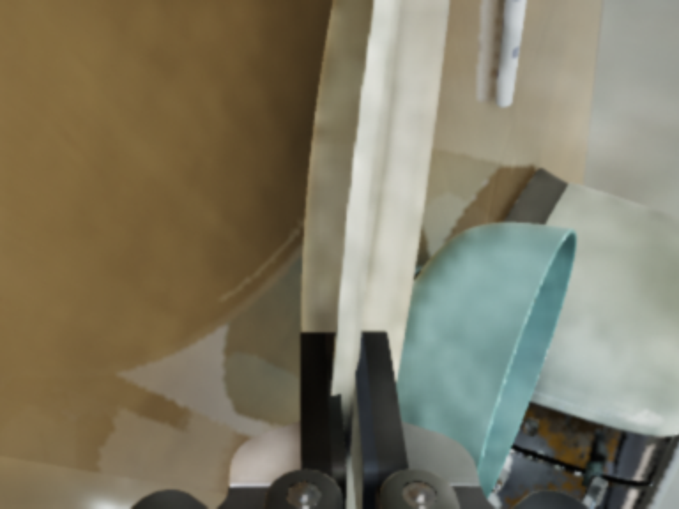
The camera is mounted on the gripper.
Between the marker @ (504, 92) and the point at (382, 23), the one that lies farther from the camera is the marker @ (504, 92).
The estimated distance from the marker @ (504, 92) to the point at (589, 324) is 0.19 m.
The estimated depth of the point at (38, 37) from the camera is 0.14 m.
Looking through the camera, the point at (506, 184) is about 0.61 m away.
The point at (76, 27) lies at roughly 0.15 m from the camera.
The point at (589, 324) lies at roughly 0.57 m from the camera.
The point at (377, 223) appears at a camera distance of 0.31 m.
